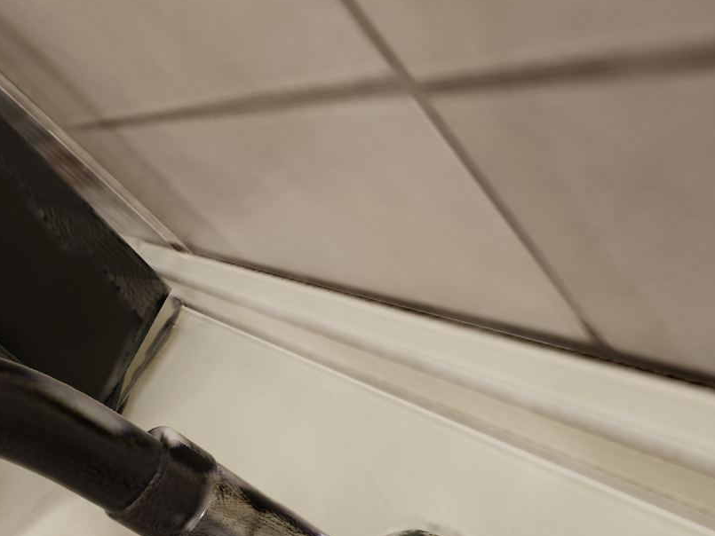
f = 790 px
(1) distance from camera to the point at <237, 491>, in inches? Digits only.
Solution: 6.5
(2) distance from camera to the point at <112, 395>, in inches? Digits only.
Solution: 14.4
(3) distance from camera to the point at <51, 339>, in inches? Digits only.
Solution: 13.6
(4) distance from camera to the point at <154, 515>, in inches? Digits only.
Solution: 6.0
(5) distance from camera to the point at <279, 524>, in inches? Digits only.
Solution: 6.7
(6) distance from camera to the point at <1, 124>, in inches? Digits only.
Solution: 13.2
